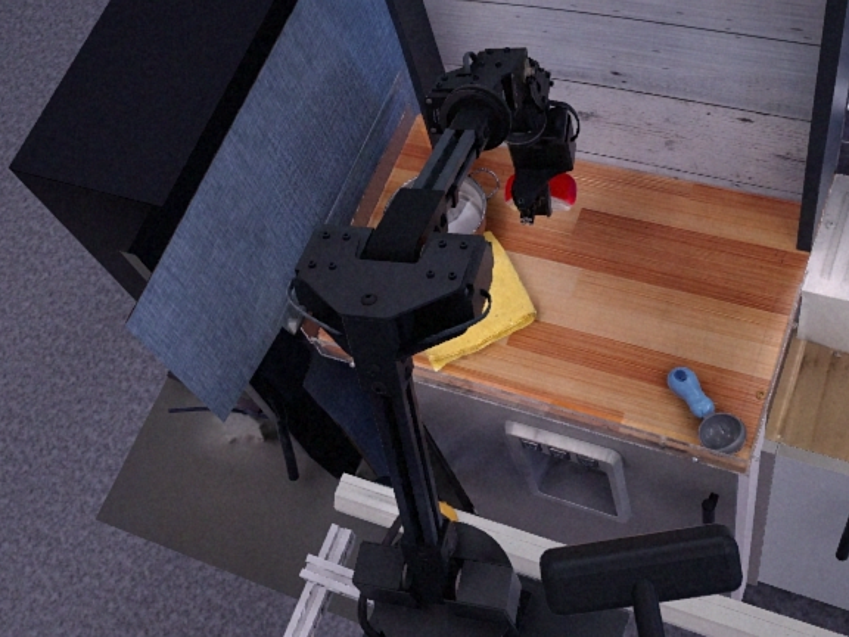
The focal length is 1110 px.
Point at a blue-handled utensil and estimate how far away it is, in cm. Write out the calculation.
Position in the image: (715, 428)
Edge pixels: (667, 379), (739, 450)
Apparent span = √((739 - 667)² + (450 - 379)²) = 101 px
Real span ≈ 8.1 cm
Depth = focal length · real span / apparent span = 1110 · 8.1 / 101 = 89.0 cm
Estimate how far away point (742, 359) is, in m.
0.921
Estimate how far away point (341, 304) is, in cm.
57.8
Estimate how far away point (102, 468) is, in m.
1.737
